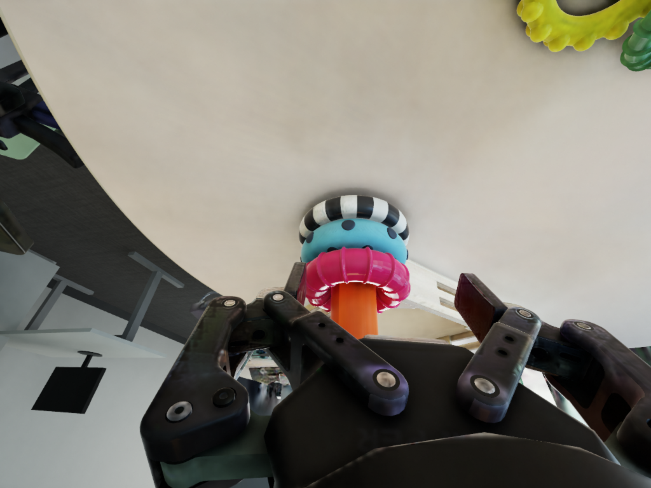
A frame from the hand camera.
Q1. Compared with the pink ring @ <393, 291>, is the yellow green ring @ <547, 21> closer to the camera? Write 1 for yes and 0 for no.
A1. 1

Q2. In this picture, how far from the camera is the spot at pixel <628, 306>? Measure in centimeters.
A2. Roughly 38.5 centimeters

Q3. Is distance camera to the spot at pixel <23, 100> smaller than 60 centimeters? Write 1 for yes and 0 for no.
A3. 1

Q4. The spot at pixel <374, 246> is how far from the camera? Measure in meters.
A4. Roughly 0.220 meters

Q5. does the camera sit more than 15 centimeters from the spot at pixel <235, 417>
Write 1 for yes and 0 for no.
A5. 0

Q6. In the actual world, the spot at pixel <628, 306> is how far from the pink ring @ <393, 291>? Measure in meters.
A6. Roughly 0.401 meters

